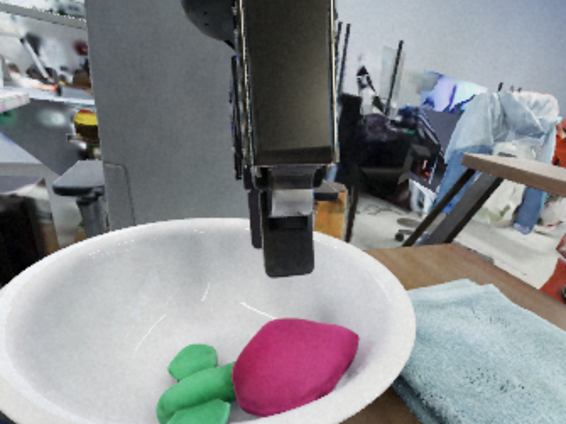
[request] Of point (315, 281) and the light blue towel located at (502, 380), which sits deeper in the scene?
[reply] point (315, 281)
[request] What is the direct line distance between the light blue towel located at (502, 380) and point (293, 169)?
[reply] 191 millimetres
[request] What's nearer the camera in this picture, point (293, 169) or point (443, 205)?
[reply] point (293, 169)
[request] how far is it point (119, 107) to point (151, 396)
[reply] 641 millimetres
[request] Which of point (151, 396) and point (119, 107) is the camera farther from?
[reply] point (119, 107)
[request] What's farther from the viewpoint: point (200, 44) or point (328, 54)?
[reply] point (200, 44)
